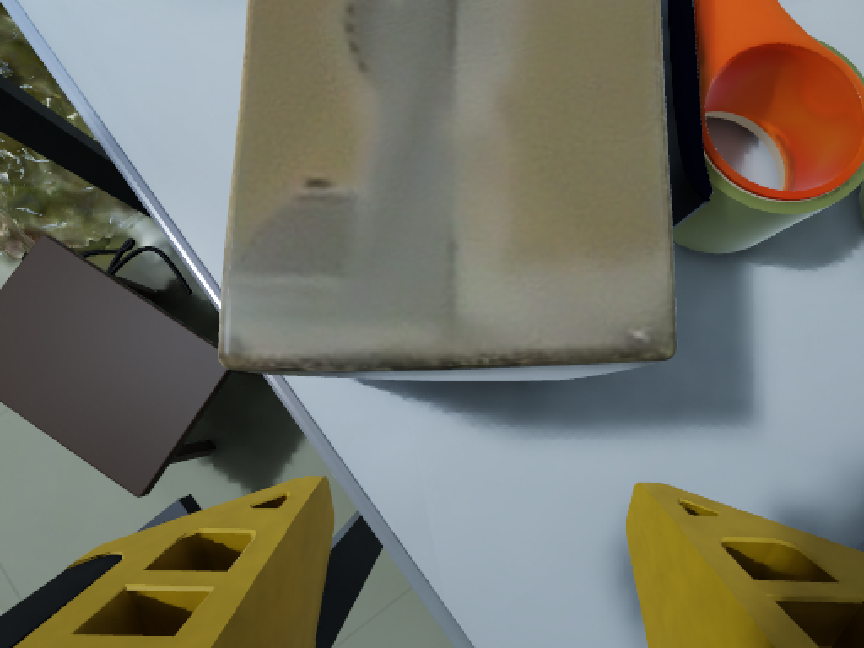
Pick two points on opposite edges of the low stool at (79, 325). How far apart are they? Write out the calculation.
Physical size ≈ 40.6 cm
Edge pixels: (10, 276), (204, 413)
Apparent size = √((204 - 10)² + (413 - 276)²) = 237 px
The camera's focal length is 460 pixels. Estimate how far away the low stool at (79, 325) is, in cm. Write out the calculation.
Depth = focal length × physical size / apparent size = 460 × 40.6 / 237 = 78.8 cm
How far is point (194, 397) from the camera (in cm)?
73.9
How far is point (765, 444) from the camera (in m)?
0.248
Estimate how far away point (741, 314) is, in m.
0.256
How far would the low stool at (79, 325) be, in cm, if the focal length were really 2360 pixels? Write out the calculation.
Depth = focal length × physical size / apparent size = 2360 × 40.6 / 237 = 404.3 cm
